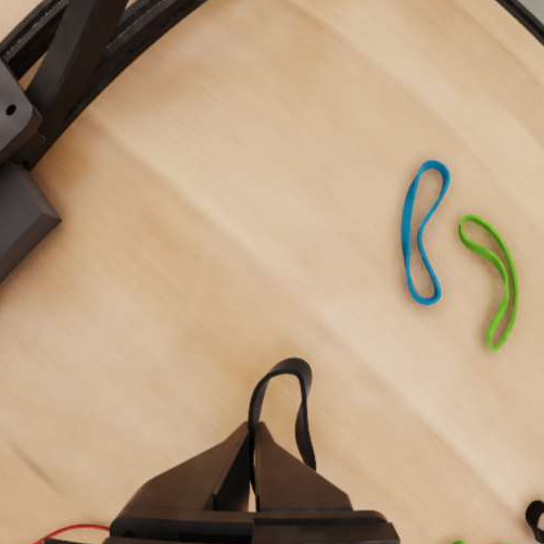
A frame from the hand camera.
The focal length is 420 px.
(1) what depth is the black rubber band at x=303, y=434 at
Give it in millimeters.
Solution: 148
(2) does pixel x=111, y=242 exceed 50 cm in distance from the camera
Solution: no
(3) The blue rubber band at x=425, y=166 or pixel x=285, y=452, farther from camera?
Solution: blue rubber band at x=425, y=166
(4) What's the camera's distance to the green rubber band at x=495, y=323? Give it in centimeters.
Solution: 20.3
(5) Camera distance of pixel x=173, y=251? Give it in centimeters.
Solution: 20.8
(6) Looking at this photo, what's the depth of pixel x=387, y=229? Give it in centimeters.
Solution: 21.2
